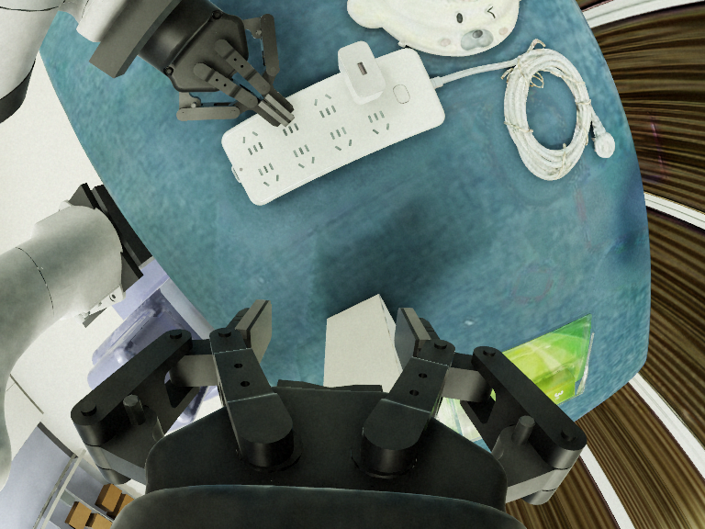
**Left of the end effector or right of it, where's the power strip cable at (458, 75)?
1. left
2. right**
2

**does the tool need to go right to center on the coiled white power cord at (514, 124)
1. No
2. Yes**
2

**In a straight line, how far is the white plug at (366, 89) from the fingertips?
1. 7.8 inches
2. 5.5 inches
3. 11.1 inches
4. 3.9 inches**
1

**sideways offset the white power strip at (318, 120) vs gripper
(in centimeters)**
1.9 centimeters to the left

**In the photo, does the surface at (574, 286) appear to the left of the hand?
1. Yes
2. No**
2

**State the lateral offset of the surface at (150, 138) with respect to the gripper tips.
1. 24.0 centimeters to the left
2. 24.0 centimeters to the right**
1

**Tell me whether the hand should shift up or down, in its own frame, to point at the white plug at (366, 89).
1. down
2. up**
2

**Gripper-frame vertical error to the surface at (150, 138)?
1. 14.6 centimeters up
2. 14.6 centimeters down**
1

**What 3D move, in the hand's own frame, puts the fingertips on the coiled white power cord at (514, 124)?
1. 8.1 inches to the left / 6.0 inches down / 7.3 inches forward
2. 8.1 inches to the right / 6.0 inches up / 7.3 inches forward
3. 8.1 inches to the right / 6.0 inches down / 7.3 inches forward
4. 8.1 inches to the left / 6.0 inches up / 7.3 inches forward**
2

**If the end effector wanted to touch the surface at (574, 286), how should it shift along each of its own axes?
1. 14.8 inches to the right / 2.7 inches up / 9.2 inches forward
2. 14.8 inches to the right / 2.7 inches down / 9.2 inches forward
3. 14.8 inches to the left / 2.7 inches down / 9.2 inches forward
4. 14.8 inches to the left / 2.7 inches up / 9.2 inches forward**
2

